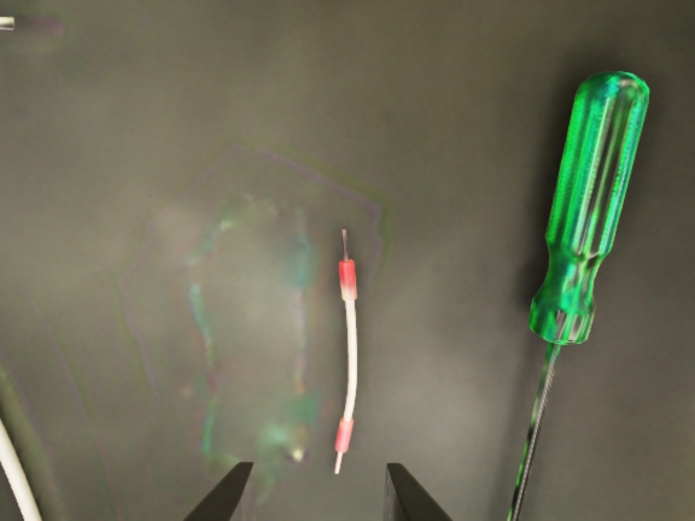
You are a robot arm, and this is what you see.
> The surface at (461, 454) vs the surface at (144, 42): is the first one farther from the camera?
yes
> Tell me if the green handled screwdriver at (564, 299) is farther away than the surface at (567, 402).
no
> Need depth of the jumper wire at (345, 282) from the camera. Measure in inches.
roughly 6.0 inches
